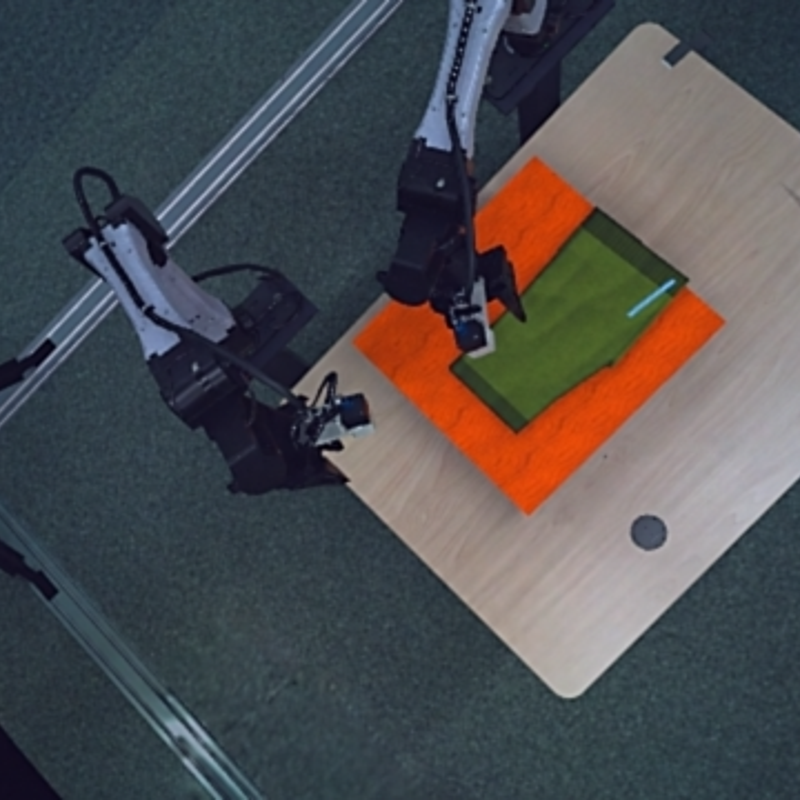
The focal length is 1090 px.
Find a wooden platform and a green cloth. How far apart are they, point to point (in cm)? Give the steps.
Wooden platform: at (421, 361), depth ~ 149.8 cm
Green cloth: at (625, 301), depth ~ 143.5 cm
Offset in the image plane ~ 27.4 cm
Depth offset = 149.8 - 143.5 = 6.3 cm
Straight-line distance = sqrt(offset in the image plane**2 + depth offset**2) = sqrt(27.4**2 + 6.3**2) = 28.1 cm
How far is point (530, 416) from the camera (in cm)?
144.5
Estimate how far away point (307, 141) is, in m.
2.37
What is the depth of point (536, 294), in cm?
146.3
